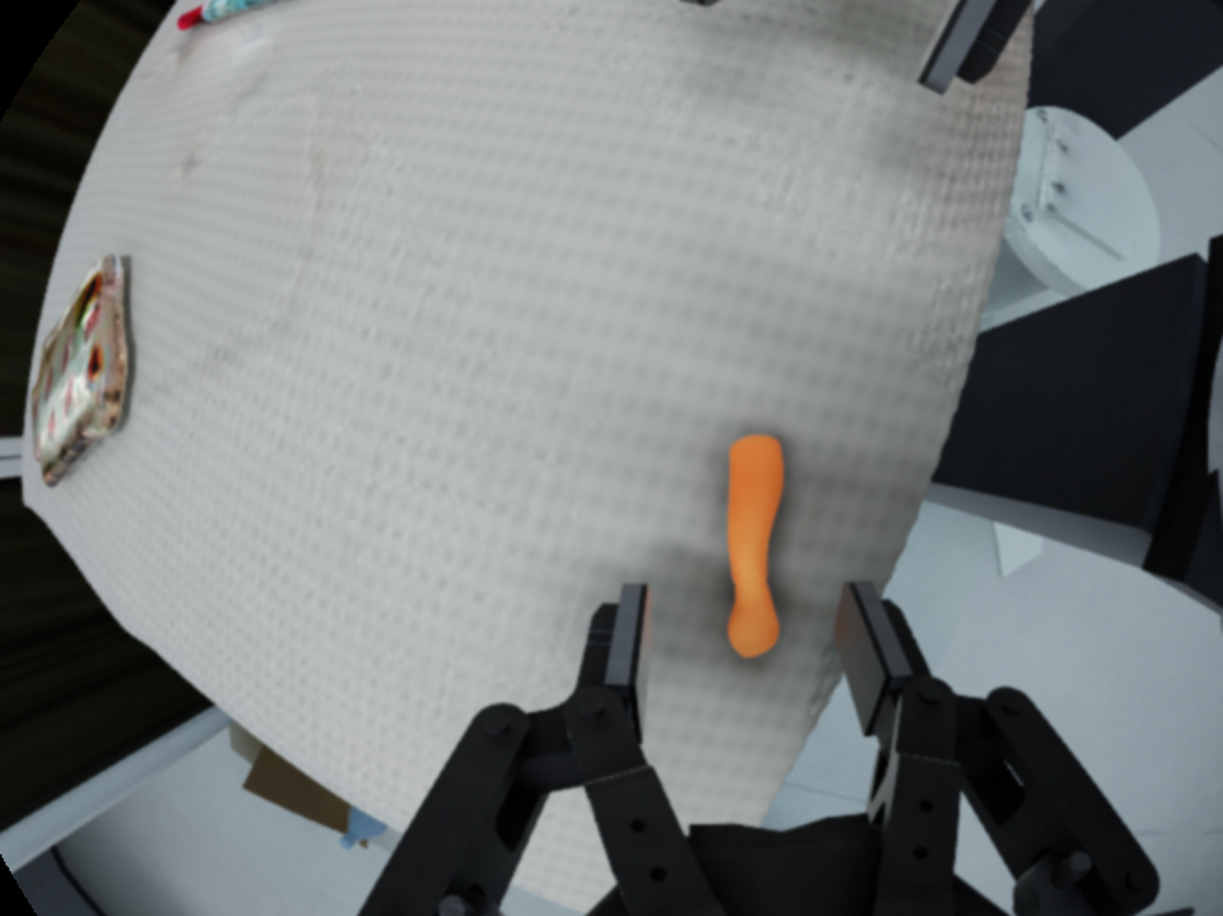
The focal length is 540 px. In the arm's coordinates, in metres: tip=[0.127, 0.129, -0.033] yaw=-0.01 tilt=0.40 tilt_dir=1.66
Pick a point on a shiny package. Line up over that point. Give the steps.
Shiny package: pixel (90, 414)
Spot straight below the gripper: (742, 591)
Error right in the picture ≈ -0.353 m
Error up in the picture ≈ 0.072 m
Picture right, in the arm's axes = (cos(yaw), sin(yaw)) = (cos(-0.01), sin(-0.01)) = (1.000, -0.010)
Picture up, in the arm's axes = (-sin(yaw), cos(yaw)) = (0.010, 1.000)
Move = error right × picture right + error up × picture up = -0.353 × (1.000, -0.010) + 0.072 × (0.010, 1.000) = (-0.352, 0.076) m
New position = tip + move = (0.127, 0.129) + (-0.352, 0.076) = (-0.225, 0.205) m
Length of the move = √((-0.352)² + 0.076²) = 0.360 m
Lined up before moving (within 0.02 m)? 0.360 ≥ 0.02, so no
